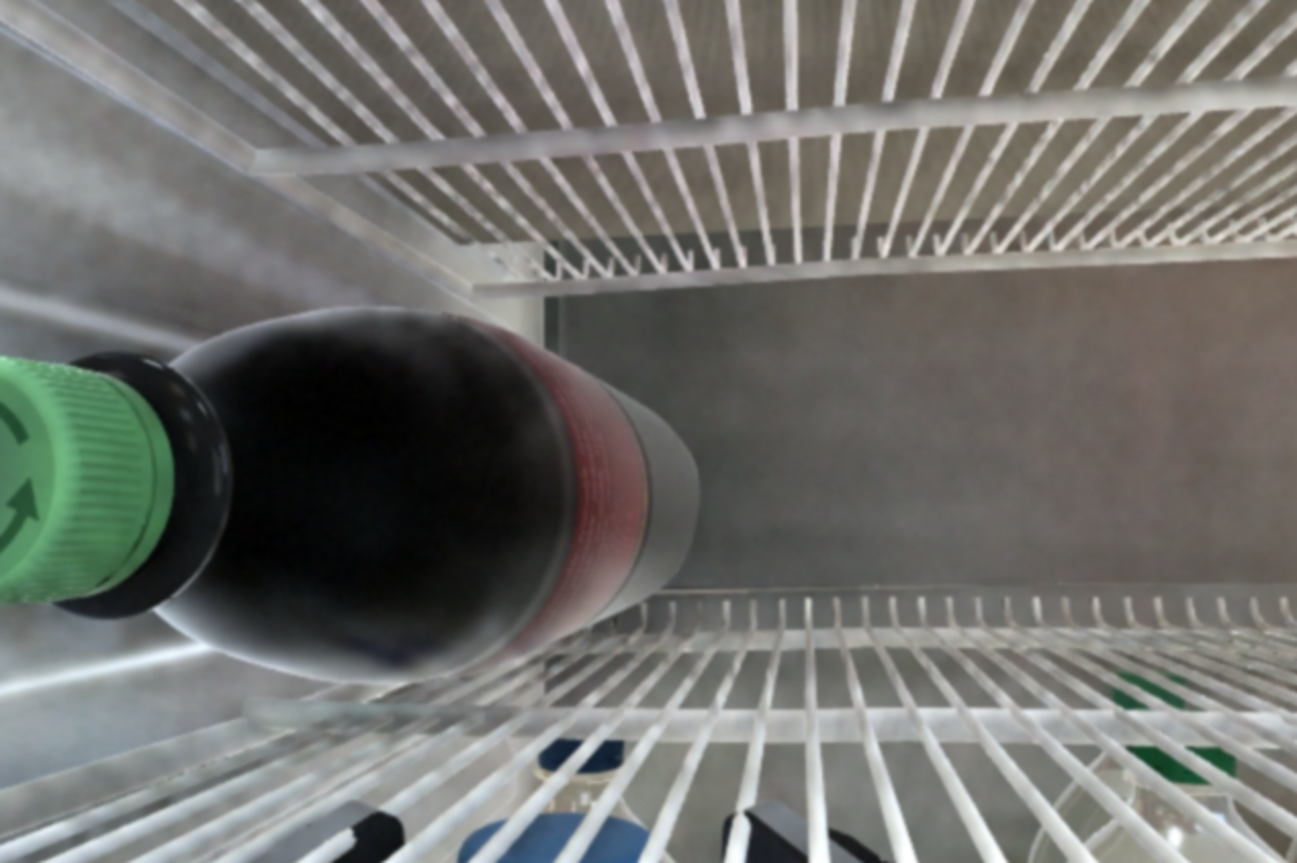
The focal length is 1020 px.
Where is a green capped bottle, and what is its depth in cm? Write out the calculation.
Location: (457, 500)
Opposite edges: (363, 682), (392, 307)
Span in the image = √((392 − 363)² + (682 − 307)²) = 376 px
True span ≈ 7.0 cm
Distance = focal length × true span ÷ span in the image = 1020 × 7.0 ÷ 376 = 19.0 cm
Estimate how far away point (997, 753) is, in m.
0.172
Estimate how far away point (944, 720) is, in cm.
21.1
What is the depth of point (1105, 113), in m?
0.218
